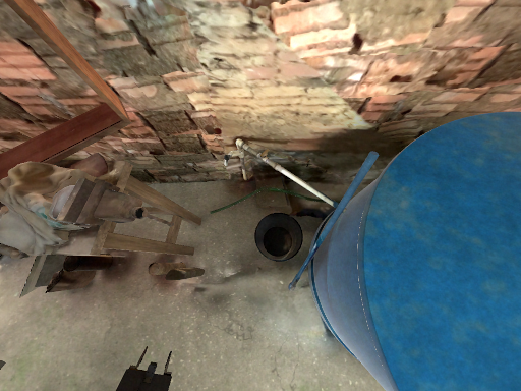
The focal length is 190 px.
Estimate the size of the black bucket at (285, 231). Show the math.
Real size: about 24.7 cm
Opposite edges: (278, 213), (278, 261)
Size in the image = 261 - 213 = 48 px
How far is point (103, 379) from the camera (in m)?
0.994
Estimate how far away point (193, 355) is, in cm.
100.4
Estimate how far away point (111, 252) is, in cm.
122.0
